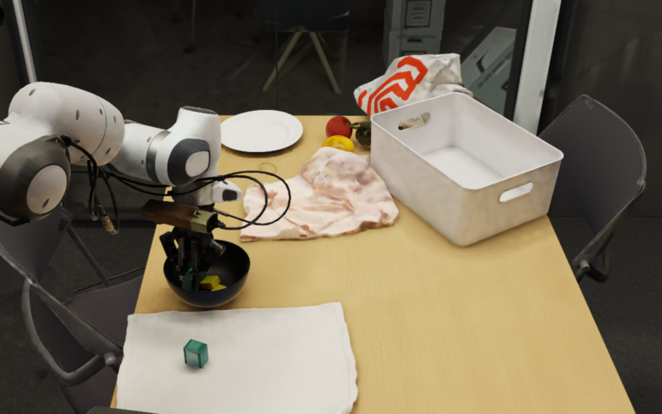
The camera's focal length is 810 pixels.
Please compare the white plastic bin at (452, 167) and the green block at (200, 354) and say which is nearer to the camera.
a) the white plastic bin
b) the green block
b
depth from camera for the white plate at (272, 136)
a) 7.2ft
b) 13.6ft
a
Which is closer: the spot at pixel (207, 328), the chair at (595, 181)?
a) the spot at pixel (207, 328)
b) the chair at (595, 181)
a
How much distance separates the camera from the spot at pixel (227, 128)?
a) 7.2ft
b) 3.6ft
a
Quick one: depth of the spot at pixel (383, 259)?
a) 3.3ft
b) 5.7ft
b
Let me know the depth of the spot at pixel (507, 169).
a) 53.5ft
b) 13.2ft
c) 26.6ft
d) 6.6ft
d
